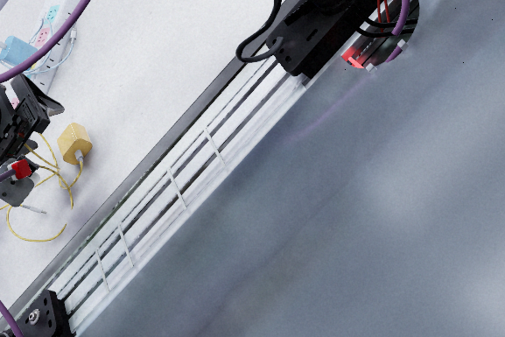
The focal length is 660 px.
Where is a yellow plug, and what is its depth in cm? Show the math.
Pixel: (71, 150)
Edge pixels: (64, 161), (84, 127)
Size in pixels = √((84 − 64)² + (161 − 127)²) = 39 px
Physical size ≈ 5.8 cm
Distance from the camera = focal length × physical size ÷ size in pixels = 660 × 5.8 ÷ 39 = 98.2 cm
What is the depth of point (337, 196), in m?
0.620
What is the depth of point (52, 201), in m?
0.942
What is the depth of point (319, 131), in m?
0.664
